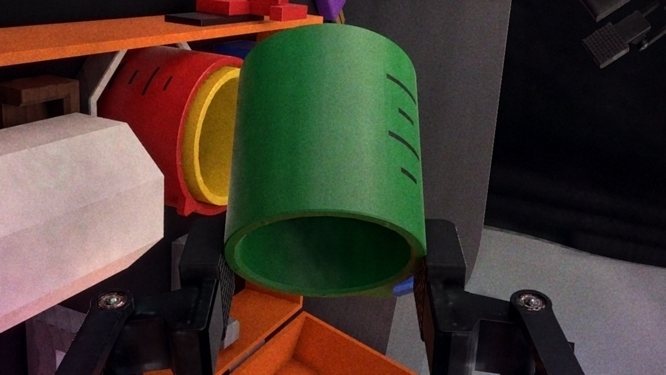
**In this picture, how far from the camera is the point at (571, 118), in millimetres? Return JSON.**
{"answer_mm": 1053}

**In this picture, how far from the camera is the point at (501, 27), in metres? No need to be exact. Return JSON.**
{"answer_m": 0.83}

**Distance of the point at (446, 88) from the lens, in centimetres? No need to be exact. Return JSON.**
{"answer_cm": 67}

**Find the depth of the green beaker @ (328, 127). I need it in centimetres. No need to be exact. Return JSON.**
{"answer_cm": 14}

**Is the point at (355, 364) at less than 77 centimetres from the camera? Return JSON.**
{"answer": true}

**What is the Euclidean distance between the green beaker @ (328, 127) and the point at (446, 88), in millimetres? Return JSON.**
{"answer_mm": 548}

